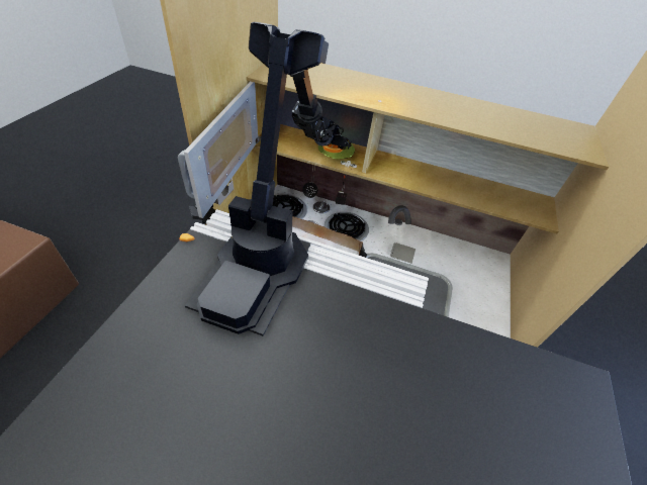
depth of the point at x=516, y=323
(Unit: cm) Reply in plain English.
89.7 cm or so.
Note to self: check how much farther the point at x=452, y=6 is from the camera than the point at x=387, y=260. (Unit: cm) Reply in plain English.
The point at x=452, y=6 is 110.1 cm farther back.
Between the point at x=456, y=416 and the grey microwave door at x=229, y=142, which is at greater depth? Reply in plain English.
The grey microwave door at x=229, y=142, by depth.
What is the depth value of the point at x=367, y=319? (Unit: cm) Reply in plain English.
60.7 cm, roughly.
